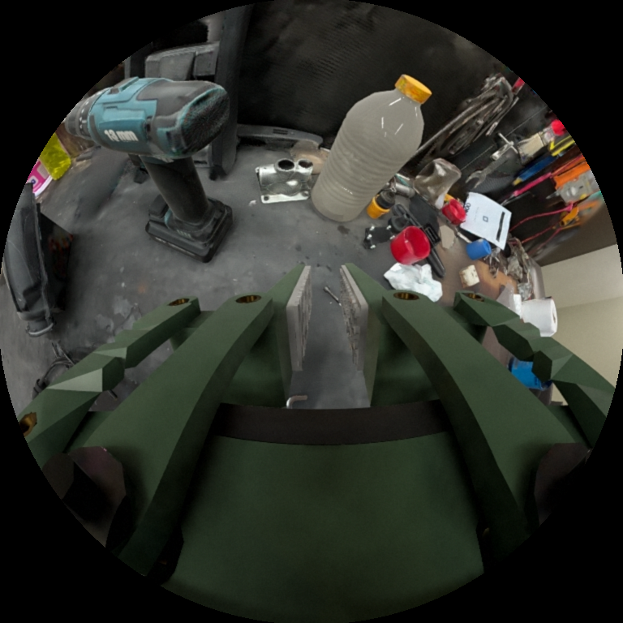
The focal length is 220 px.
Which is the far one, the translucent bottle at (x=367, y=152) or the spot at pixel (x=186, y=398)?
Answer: The translucent bottle at (x=367, y=152).
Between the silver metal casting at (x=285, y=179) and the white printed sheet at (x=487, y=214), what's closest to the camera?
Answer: The silver metal casting.
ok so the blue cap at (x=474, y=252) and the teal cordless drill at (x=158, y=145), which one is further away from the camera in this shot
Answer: The blue cap.
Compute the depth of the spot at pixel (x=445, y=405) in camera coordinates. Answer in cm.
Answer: 1.9cm.
